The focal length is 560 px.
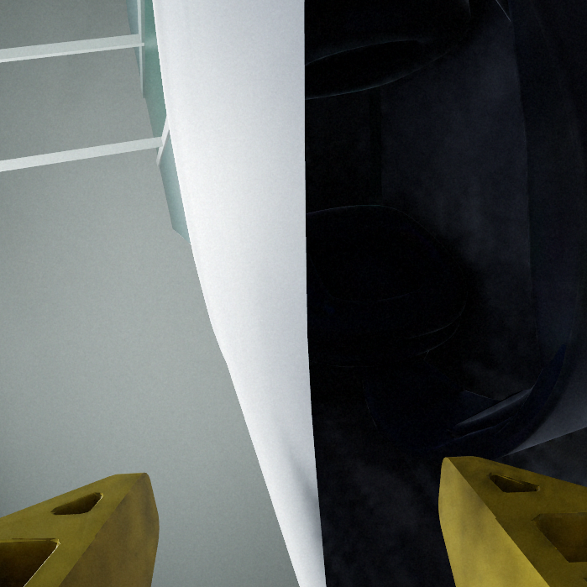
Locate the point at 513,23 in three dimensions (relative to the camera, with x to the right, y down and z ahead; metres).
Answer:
(0.043, -0.053, 0.109)

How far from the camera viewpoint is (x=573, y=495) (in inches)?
2.92

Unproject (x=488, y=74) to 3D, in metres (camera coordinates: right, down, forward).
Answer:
(0.070, -0.079, 0.201)

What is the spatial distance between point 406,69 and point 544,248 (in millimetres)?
138

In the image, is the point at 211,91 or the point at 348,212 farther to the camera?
the point at 348,212

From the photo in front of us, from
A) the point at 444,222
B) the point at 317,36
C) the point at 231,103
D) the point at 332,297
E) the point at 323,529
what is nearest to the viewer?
the point at 231,103

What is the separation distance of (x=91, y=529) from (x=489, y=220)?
18.9 cm

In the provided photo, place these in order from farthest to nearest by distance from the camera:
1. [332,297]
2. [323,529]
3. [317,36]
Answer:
[332,297] > [323,529] > [317,36]

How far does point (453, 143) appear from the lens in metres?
0.233

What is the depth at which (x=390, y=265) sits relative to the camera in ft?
0.860

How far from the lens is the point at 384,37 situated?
0.183 meters

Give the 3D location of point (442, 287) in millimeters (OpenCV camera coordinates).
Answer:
(62, -2, 234)

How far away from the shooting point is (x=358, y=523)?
214mm

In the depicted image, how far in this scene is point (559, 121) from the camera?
0.107 m

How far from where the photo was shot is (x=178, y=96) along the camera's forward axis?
0.543 feet

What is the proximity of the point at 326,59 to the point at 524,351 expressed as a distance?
0.471 feet

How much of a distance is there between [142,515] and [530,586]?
5.7 cm

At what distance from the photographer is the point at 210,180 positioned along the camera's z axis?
0.410ft

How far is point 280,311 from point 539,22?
79mm

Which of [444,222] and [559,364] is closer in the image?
[559,364]

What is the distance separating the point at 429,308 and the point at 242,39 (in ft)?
0.559

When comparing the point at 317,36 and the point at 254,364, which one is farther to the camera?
the point at 317,36

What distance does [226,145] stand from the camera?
96 millimetres
